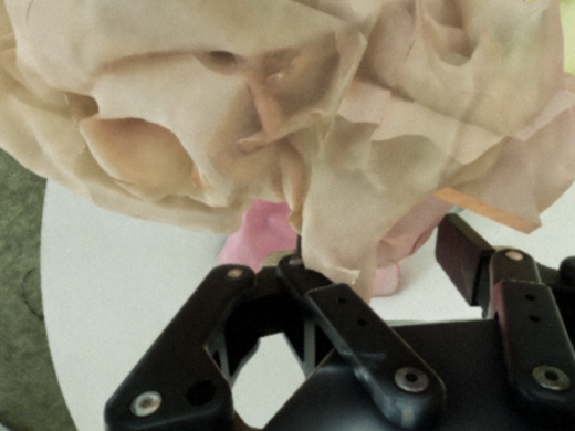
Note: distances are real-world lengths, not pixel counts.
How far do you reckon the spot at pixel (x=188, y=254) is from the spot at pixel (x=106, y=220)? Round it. 9 cm
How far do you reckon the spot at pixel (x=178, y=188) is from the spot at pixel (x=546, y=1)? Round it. 11 cm
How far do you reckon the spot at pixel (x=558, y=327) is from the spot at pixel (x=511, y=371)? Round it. 2 cm
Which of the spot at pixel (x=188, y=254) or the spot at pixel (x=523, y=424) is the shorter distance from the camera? The spot at pixel (x=523, y=424)
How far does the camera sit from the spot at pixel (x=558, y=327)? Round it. 8 cm
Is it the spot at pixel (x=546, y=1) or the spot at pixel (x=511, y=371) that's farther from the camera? The spot at pixel (x=546, y=1)
